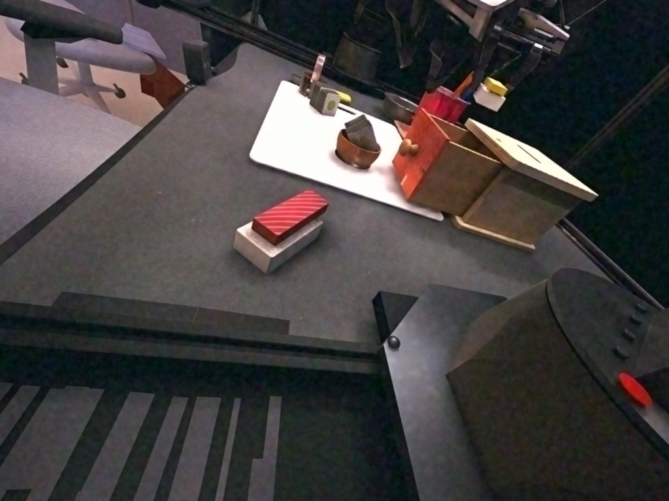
Input: What's the 3D distance the wooden box near (477, 201) to the silver metal biscuit cutter near (306, 85)? Give it in millimetres.
Output: 396
Input: What's the 3D distance the grey-green block near (326, 97) to the point at (48, 436)? Give it in millimetres.
Output: 518
Input: What's the 3D distance the light grey block near (270, 256) to the point at (291, 115)? Give it in millimetres.
Output: 340
Input: What's the 3D distance the point at (591, 155) to the point at (436, 346)? Give it in millimetres.
Output: 652
Input: What's the 3D distance the point at (301, 451) to the point at (264, 114)? Give it in millimetres.
Output: 437
Input: What's the range from the camera to the point at (291, 115)? Give it in millimetres.
Output: 443
Input: depth of the grey-green block near (326, 97)
Give it in millimetres.
Output: 478
Input: camera to the light grey block near (270, 256) distance pls
Give it in millimetres.
Output: 193
